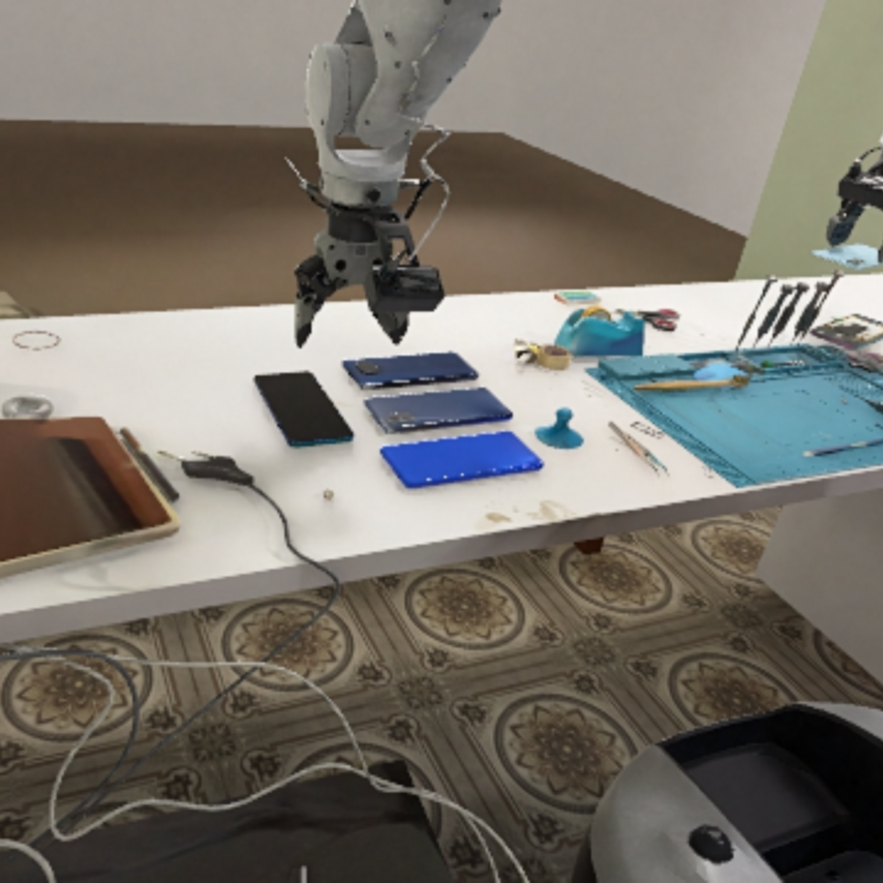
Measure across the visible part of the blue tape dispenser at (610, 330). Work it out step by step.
Physical size ≈ 11.9 cm
Edges: (559, 328), (644, 332)
Apparent size = √((644 - 559)² + (332 - 328)²) = 85 px
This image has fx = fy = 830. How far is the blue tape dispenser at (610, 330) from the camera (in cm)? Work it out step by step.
Depth = focal length × physical size / apparent size = 830 × 11.9 / 85 = 116.2 cm
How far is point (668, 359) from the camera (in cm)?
115.1
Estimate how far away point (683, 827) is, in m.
0.95
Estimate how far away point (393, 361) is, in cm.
106.7
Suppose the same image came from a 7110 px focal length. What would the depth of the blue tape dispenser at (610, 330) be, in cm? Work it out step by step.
Depth = focal length × physical size / apparent size = 7110 × 11.9 / 85 = 995.4 cm
